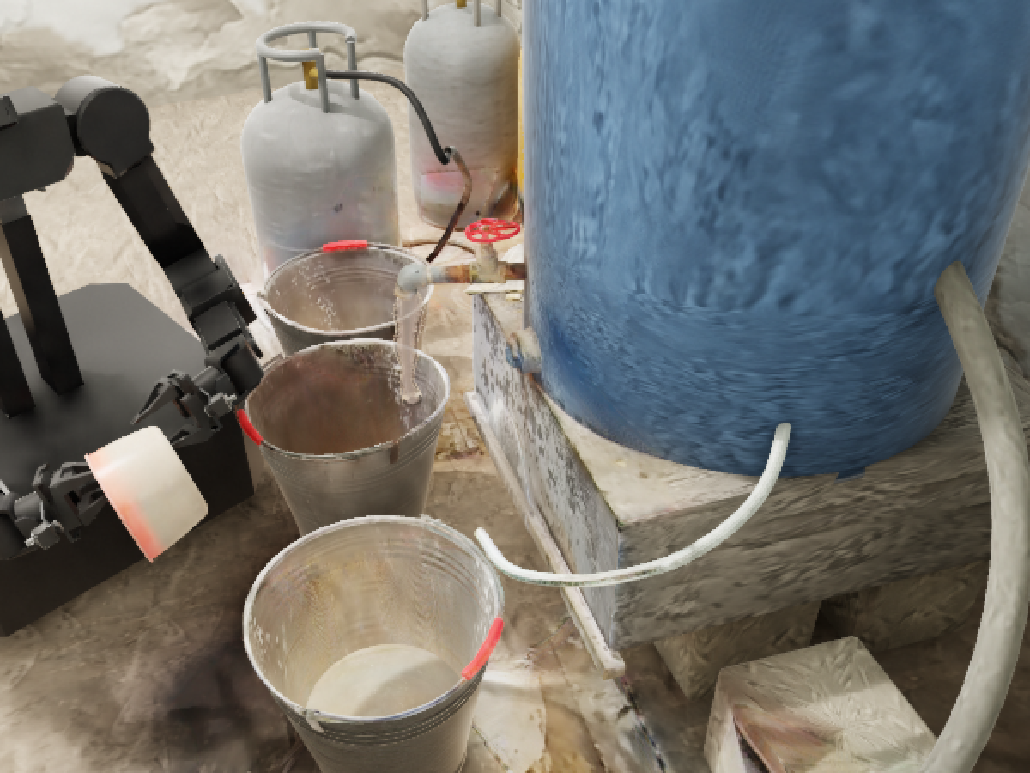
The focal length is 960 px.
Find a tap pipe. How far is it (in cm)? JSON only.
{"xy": [495, 270], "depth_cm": 135.8}
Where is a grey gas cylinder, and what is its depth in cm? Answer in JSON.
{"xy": [339, 146], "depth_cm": 196.9}
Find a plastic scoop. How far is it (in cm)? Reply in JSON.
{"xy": [139, 464], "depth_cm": 118.5}
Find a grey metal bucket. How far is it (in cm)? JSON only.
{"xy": [393, 588], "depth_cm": 143.3}
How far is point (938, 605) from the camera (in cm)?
145.9
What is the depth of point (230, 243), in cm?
273.5
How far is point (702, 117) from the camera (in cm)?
96.6
